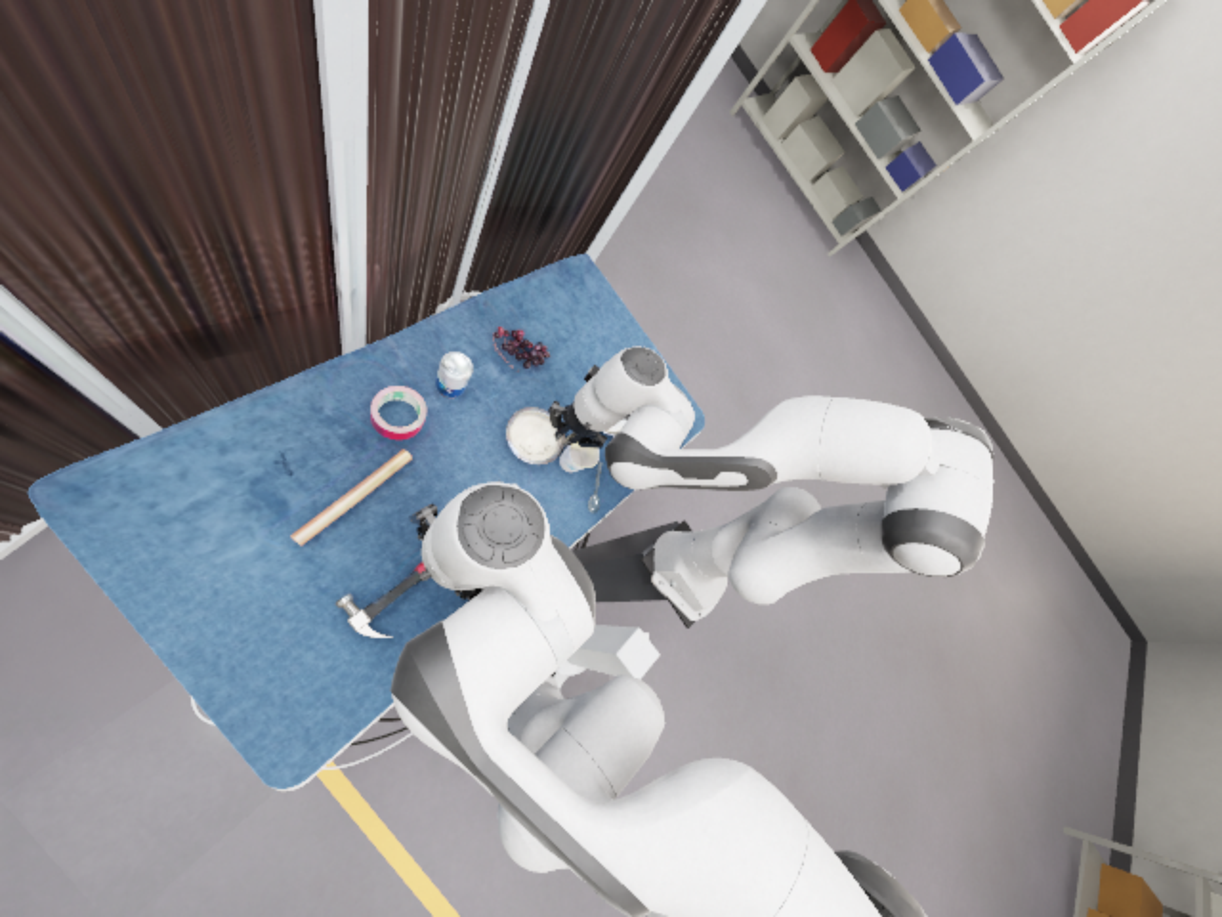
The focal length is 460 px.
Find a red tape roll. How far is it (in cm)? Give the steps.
Position in the image: (417, 426)
Edges: (398, 385), (398, 438)
Span in pixels = 438 − 385 = 53 px
Real span ≈ 10.7 cm
Distance = focal length × real span ÷ span in pixels = 460 × 10.7 ÷ 53 = 92.9 cm
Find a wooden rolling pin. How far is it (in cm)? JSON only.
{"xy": [340, 507], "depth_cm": 84.2}
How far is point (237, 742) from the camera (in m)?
0.713
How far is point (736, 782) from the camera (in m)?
0.344
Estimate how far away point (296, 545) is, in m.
0.817
